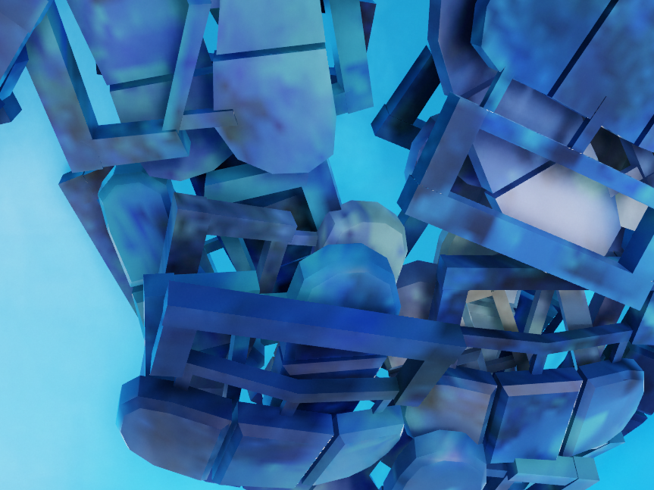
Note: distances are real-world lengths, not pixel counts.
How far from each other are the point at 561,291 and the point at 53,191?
0.178 ft

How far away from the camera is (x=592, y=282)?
6.0cm

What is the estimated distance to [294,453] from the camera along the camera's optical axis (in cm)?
6.5

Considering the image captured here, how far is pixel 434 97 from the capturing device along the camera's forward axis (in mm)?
73

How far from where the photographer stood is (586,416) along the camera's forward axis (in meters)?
0.073

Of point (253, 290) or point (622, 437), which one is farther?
point (622, 437)

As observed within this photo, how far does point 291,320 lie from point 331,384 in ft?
0.035

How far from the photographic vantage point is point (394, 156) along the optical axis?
0.247 ft

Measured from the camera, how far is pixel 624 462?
0.101 m

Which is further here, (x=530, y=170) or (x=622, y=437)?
(x=622, y=437)

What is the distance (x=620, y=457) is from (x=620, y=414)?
1.23 inches

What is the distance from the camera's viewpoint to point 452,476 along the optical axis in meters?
0.072

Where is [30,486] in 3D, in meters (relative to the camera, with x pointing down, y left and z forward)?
(0.031, 0.039, 0.088)

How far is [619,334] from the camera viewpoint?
7.2cm

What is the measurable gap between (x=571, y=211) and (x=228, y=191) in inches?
1.25

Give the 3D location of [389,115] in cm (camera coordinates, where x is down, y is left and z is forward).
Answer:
(-1.3, -0.6, 6.9)

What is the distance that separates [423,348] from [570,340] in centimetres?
2.1

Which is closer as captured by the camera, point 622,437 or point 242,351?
point 242,351

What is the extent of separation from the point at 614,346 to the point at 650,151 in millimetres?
24

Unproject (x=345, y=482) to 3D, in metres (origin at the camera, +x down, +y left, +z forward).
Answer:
(0.033, -0.003, 0.094)

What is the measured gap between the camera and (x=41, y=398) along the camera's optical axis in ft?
0.269
